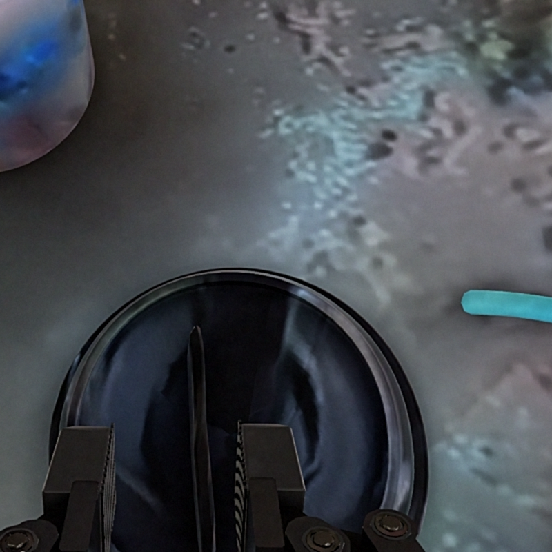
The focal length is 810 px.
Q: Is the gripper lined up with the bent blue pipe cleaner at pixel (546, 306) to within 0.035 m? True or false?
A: false
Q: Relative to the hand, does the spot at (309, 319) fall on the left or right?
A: right
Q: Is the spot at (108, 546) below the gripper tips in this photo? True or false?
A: true
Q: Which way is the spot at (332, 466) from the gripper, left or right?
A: right
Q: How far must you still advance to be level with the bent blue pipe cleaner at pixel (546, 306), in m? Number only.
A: 0.05
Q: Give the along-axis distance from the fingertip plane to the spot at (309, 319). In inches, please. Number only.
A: 2
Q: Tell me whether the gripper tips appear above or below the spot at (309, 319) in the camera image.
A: below
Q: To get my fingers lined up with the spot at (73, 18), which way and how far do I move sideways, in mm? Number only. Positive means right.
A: -26
